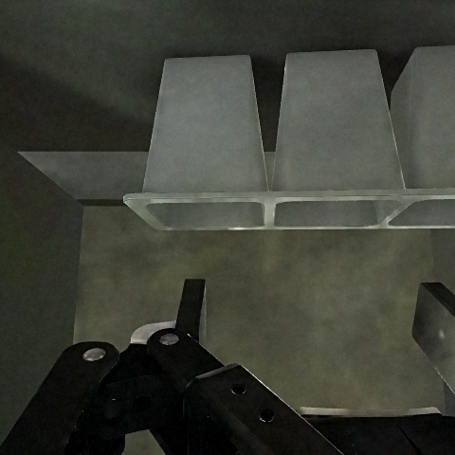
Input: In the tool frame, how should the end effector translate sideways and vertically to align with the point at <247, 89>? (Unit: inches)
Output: 0.8 to the left and 2.8 up
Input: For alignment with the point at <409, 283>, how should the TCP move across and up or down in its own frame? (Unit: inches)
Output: 4.7 to the right and 3.0 down
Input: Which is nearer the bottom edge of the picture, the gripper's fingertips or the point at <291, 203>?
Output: the gripper's fingertips
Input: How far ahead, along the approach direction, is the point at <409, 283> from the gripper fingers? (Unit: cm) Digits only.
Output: 18.0
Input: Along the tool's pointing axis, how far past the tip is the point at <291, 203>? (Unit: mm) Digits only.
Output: 26
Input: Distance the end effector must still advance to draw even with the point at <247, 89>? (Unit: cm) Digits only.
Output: 1.1
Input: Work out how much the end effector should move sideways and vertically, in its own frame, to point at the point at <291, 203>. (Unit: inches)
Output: 0.1 to the left and 1.1 up
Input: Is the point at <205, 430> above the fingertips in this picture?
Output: no
